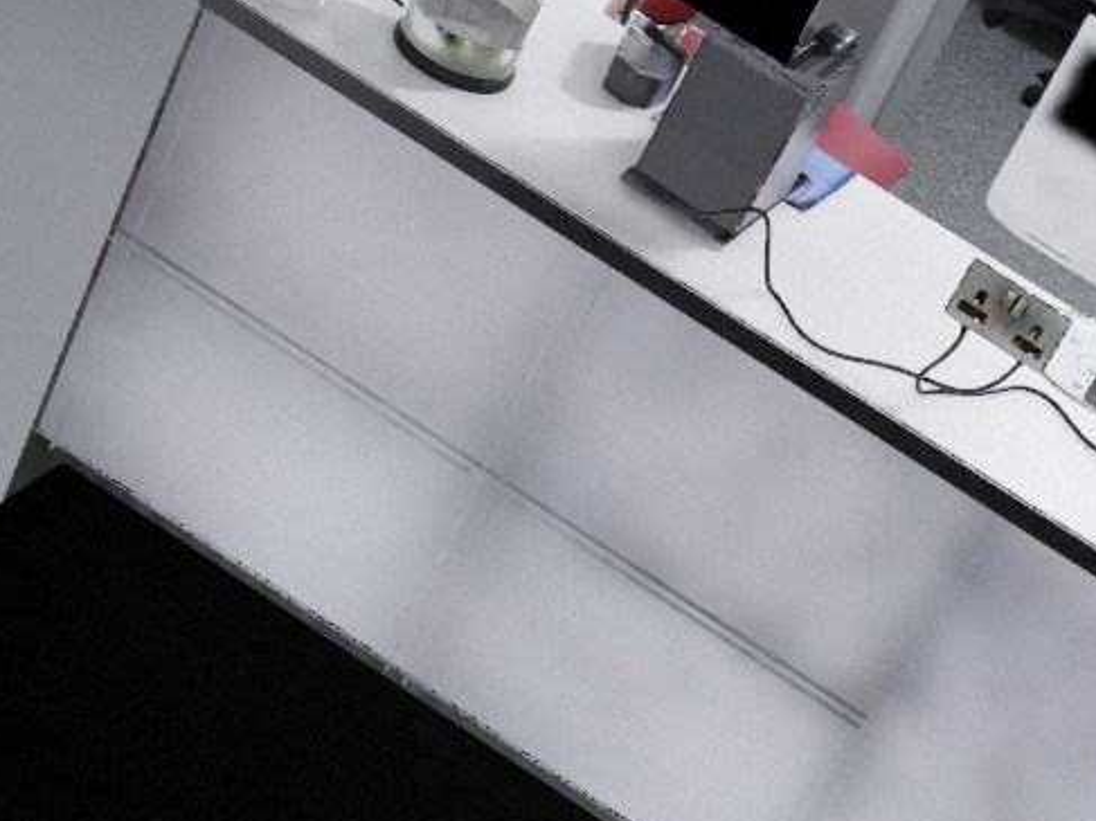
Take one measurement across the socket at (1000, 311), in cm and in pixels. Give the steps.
True span: about 14.5 cm
Endpoints: (958, 284), (1057, 347)
Span in the image = sqrt((1057 - 958)^2 + (347 - 284)^2) = 117 px
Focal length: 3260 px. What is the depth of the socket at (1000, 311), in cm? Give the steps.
Distance = focal length * true span / span in the image = 3260 * 14.5 / 117 = 404.0 cm
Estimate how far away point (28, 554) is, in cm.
467.4
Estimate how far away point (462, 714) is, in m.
4.58
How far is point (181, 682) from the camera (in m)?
4.59
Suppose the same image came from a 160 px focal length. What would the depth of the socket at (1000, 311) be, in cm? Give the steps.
Distance = focal length * true span / span in the image = 160 * 14.5 / 117 = 19.8 cm
